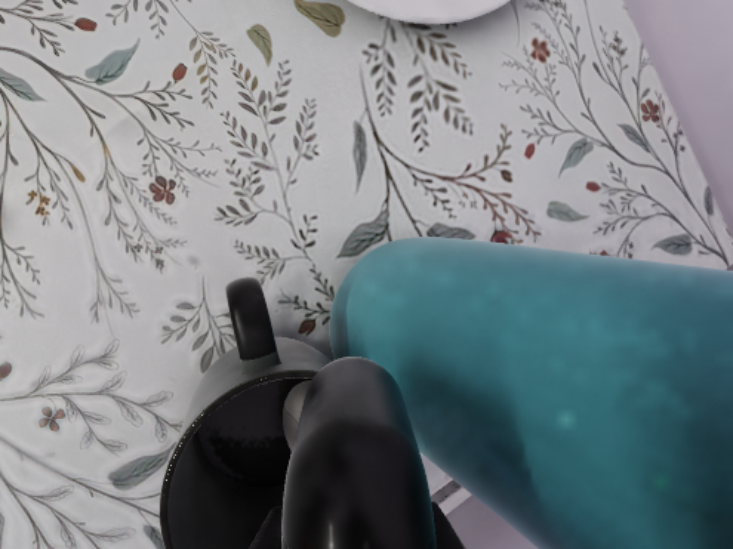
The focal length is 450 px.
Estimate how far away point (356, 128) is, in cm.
26.3
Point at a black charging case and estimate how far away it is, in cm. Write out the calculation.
Pixel: (354, 503)
Endpoints: (282, 511), (432, 511)
Apparent size = 432 − 282 = 150 px
Physical size ≈ 2.2 cm
Distance from the camera = focal length × physical size / apparent size = 450 × 2.2 / 150 = 6.6 cm
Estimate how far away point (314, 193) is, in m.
0.26
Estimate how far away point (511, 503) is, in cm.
10.7
